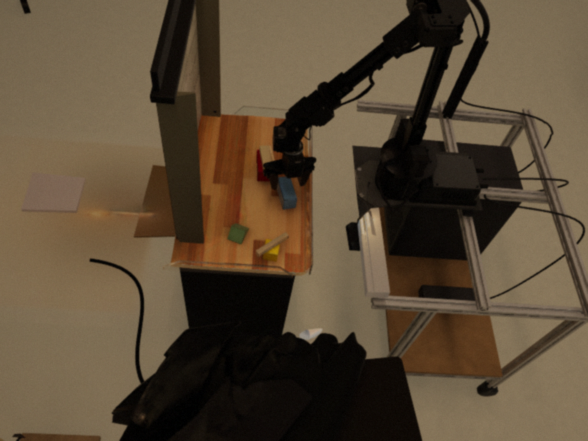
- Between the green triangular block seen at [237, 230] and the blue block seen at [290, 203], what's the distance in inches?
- Close to 4.8 inches.
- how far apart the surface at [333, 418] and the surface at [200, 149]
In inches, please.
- Approximately 23.4 inches.
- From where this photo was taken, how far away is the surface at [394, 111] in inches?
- About 50.1 inches from the camera.
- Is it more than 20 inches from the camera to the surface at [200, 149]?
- Yep
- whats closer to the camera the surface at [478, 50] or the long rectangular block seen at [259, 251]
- Closer: the long rectangular block seen at [259, 251]
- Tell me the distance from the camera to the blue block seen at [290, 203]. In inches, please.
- 40.4 inches or so.
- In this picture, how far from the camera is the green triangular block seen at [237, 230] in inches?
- It's about 38.6 inches away.
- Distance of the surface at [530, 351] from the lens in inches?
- I'd say 46.4 inches.
